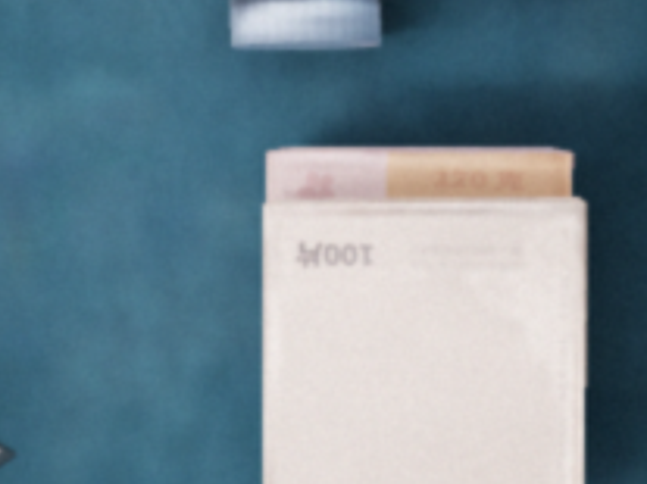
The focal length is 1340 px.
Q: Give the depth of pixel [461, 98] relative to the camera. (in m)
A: 0.340
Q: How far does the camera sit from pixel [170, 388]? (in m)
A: 0.354
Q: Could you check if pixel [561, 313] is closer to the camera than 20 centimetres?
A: no
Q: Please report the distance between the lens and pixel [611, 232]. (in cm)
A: 34.0
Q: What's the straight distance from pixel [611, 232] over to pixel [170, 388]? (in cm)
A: 12.1
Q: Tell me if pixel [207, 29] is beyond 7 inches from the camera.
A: yes
